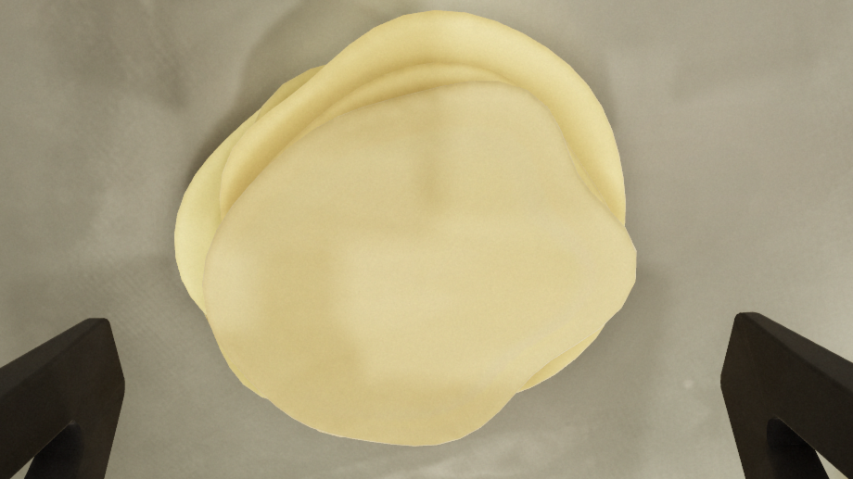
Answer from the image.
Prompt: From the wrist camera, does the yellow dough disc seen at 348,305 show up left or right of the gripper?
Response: Left.

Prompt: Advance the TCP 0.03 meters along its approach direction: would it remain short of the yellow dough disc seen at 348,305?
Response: No.

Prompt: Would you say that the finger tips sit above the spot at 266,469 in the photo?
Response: Yes.

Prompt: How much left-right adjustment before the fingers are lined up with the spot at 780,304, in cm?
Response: 8.0 centimeters to the right.

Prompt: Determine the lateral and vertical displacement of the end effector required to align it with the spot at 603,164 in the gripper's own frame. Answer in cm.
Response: 3.0 centimeters to the right, 1.7 centimeters up.

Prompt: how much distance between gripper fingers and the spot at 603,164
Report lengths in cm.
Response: 4.3 centimeters.

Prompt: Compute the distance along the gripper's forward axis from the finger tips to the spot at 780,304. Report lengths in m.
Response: 0.048 meters.

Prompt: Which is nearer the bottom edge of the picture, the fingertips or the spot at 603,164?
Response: The fingertips.

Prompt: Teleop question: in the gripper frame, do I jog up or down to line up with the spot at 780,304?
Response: Down.

